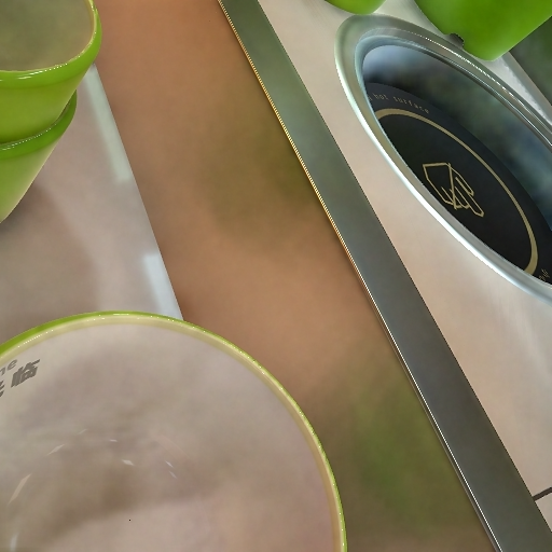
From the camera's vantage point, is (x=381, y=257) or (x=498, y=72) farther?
(x=498, y=72)

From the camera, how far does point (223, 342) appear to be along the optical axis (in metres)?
0.176

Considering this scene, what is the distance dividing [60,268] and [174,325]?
13.7 centimetres

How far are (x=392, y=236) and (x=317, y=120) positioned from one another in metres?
0.062

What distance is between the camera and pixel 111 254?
30.5cm

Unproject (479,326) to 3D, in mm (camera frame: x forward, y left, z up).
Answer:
(234, -82, -20)

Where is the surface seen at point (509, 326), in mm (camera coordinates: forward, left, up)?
(246, -99, -21)

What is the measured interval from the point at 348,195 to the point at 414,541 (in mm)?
127

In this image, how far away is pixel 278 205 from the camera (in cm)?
24.0

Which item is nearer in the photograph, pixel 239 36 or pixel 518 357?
pixel 518 357

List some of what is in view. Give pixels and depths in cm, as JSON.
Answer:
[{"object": "round black well", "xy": [427, 97], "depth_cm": 44.2}]

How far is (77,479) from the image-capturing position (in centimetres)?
18.6

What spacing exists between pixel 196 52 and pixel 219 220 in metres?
0.085

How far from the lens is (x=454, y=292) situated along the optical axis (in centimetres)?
23.9

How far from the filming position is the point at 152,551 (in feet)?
0.613

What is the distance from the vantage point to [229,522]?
19.2 centimetres

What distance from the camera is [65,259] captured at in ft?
0.947

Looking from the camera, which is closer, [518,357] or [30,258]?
[518,357]
